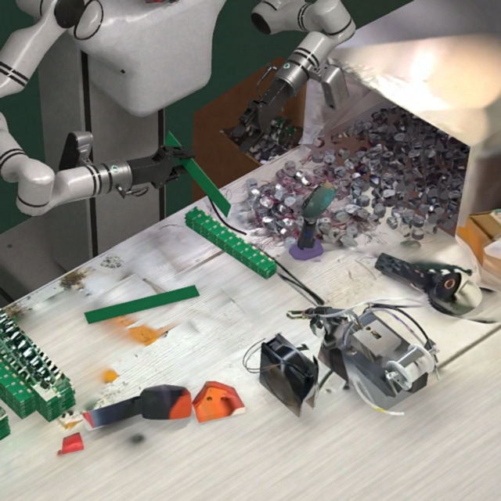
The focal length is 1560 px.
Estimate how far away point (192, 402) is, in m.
2.818
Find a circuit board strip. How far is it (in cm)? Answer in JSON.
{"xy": [223, 207], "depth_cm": 283.8}
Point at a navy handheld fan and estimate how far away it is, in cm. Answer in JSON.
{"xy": [174, 407], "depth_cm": 277.0}
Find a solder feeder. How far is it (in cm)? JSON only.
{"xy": [383, 376], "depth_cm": 280.0}
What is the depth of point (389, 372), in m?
2.775
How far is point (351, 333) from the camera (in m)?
2.878
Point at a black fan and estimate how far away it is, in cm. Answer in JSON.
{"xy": [293, 387], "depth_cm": 276.5}
